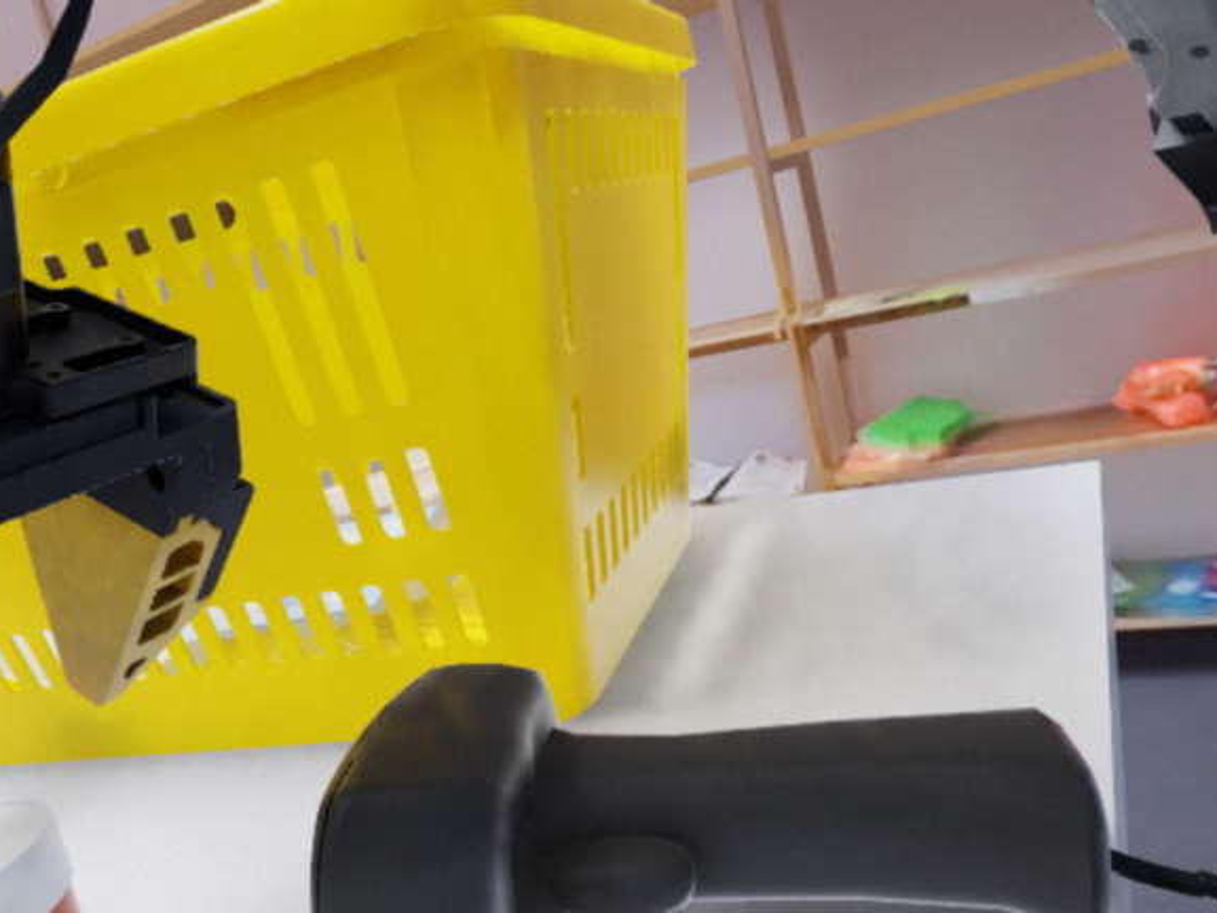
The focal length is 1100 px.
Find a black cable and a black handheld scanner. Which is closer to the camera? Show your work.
Black cable: at (1131, 867), depth ~ 21.9 cm
Black handheld scanner: at (448, 814), depth ~ 18.2 cm
Comparison: 18.2 < 21.9
Closer to the camera: black handheld scanner
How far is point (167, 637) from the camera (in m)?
0.263
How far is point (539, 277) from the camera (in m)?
0.312
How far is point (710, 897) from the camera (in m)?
0.224
